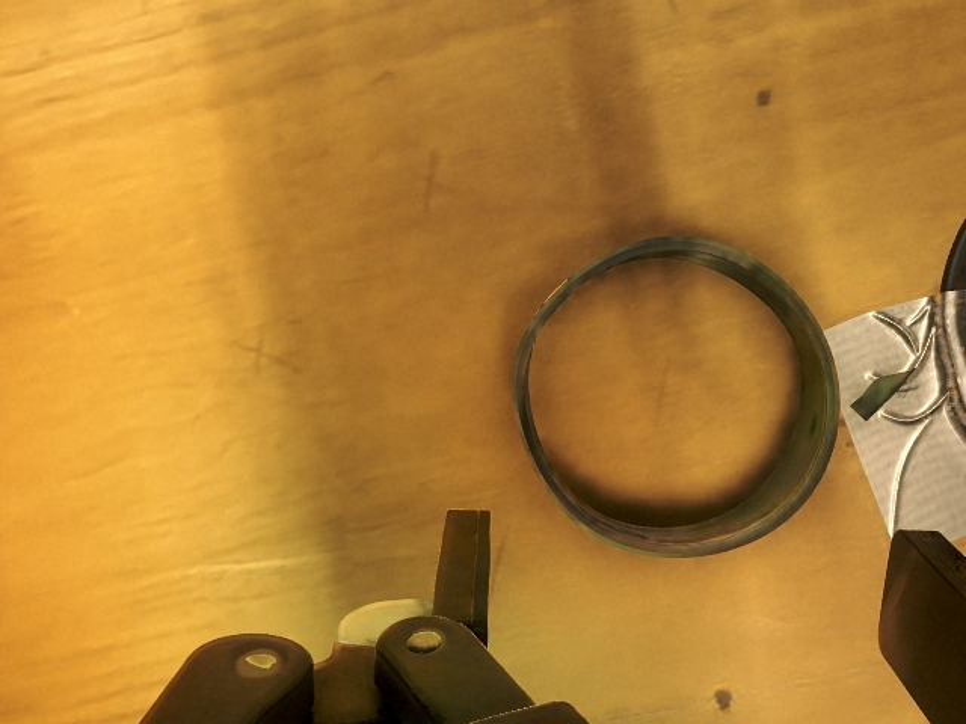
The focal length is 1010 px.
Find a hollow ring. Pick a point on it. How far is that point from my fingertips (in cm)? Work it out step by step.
Where the fingertips would meet: pixel (677, 559), depth ≈ 16.9 cm
Hollow ring: pixel (737, 266), depth ≈ 25.5 cm
Forward = object depth - fingertip depth = 25.5 - 16.9 = 8.6 cm
Right of the fingertips ≈ 3.2 cm
Down from the fingertips ≈ -5.7 cm
Total distance = √(forward² + right² + down²) = √(8.6² + 3.2² + (-5.7)²) = 10.8 cm
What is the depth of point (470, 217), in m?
0.273
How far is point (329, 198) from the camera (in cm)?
27.4
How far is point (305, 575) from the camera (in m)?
0.289
